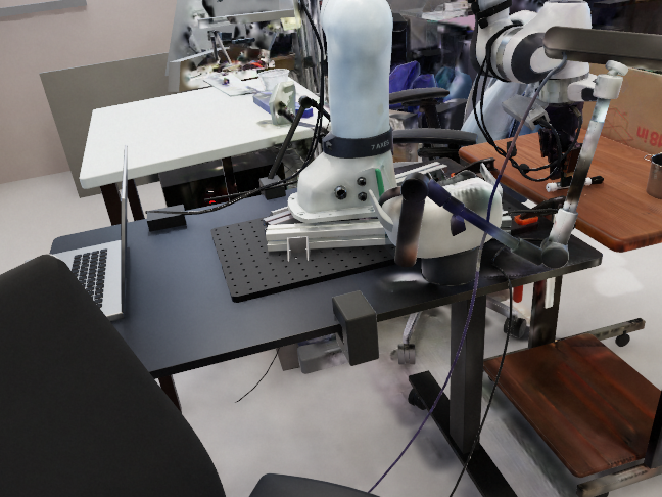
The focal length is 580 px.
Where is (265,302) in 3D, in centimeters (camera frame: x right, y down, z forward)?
(-11.4, 9.3, 99.3)

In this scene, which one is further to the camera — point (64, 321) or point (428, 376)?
point (428, 376)

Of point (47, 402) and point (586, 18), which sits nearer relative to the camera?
point (47, 402)

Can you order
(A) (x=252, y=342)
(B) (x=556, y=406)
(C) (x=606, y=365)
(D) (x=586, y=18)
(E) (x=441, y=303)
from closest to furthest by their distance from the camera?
1. (A) (x=252, y=342)
2. (E) (x=441, y=303)
3. (D) (x=586, y=18)
4. (B) (x=556, y=406)
5. (C) (x=606, y=365)

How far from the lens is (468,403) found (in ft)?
4.79

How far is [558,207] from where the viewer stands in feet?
3.74

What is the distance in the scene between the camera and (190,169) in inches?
102.96

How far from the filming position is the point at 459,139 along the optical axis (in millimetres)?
1621

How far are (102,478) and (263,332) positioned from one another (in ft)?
1.27

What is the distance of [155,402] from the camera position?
2.007 feet

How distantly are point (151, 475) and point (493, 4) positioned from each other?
0.99 meters

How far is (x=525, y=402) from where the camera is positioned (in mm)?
1652

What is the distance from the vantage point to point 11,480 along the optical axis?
482 mm

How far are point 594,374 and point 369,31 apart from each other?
51.47 inches

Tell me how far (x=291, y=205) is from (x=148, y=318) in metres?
0.35

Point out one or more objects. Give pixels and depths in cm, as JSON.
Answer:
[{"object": "pale grey-green block", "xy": [277, 105], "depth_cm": 164.4}]

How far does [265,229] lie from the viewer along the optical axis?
1176mm

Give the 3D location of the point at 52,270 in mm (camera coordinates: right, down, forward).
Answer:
(-255, 20, 520)
